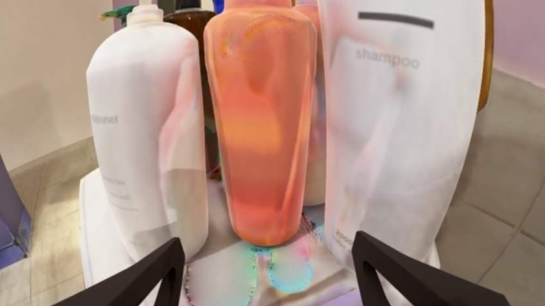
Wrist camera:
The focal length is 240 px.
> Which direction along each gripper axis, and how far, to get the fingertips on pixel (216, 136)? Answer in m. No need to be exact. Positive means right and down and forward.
(-0.06, 0.02, 0.22)
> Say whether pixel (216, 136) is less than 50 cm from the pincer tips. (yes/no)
Yes
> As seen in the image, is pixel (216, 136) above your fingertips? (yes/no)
Yes
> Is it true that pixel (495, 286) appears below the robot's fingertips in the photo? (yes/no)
Yes
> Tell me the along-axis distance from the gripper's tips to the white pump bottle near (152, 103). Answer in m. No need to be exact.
0.05
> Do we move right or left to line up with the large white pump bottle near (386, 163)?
right
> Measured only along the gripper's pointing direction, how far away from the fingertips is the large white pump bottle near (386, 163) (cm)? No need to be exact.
3
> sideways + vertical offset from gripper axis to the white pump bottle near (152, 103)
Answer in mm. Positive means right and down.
(-66, -59)
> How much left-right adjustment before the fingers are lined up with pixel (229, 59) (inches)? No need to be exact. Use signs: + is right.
-1
